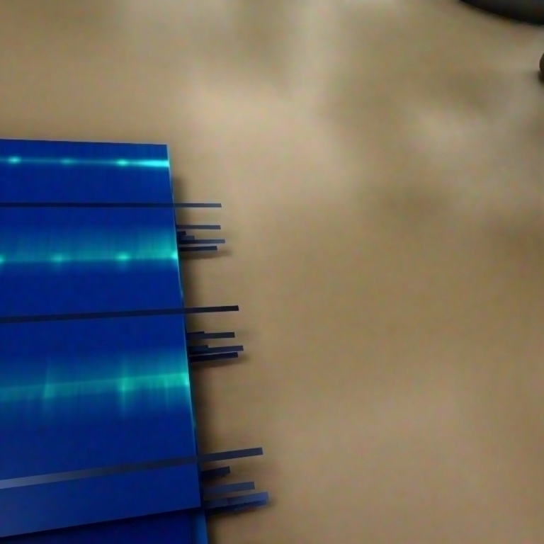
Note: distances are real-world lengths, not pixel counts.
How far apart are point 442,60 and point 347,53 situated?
0.054 m

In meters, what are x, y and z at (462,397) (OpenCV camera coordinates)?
(0.054, 0.035, 0.141)

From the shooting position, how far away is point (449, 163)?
8.17 inches

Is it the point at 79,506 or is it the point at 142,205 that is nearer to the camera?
the point at 79,506

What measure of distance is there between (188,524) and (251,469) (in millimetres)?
23

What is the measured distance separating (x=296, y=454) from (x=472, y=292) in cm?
8.4

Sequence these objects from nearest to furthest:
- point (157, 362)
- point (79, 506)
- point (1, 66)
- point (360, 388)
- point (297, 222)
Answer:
1. point (79, 506)
2. point (157, 362)
3. point (360, 388)
4. point (297, 222)
5. point (1, 66)

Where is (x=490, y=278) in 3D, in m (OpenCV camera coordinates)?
(0.075, 0.002, 0.171)

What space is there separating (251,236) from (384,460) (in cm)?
7.7

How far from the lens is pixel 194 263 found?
0.151 meters

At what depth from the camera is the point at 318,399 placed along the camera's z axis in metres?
0.132

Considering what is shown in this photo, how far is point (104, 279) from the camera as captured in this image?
0.126 meters

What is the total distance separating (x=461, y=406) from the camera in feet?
0.456

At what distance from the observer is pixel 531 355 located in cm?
15.4

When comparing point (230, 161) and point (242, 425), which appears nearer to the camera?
point (242, 425)

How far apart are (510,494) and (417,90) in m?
0.183

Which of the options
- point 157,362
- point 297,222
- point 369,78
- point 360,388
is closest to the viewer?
point 157,362

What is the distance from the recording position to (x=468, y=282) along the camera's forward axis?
0.168m

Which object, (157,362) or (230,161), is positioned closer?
(157,362)

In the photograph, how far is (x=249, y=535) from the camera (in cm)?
10.9

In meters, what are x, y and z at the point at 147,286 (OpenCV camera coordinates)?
(-0.032, 0.004, 0.127)

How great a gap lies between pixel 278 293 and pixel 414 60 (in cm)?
17.2

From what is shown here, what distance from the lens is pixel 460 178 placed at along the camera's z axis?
20.3 cm
